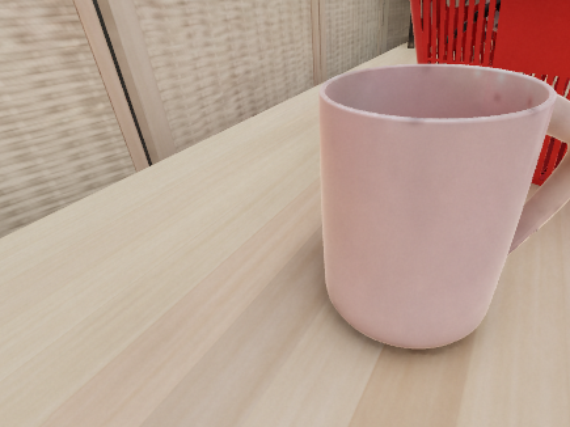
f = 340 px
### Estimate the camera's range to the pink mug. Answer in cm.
10.4 cm

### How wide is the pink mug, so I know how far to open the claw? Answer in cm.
10.5 cm

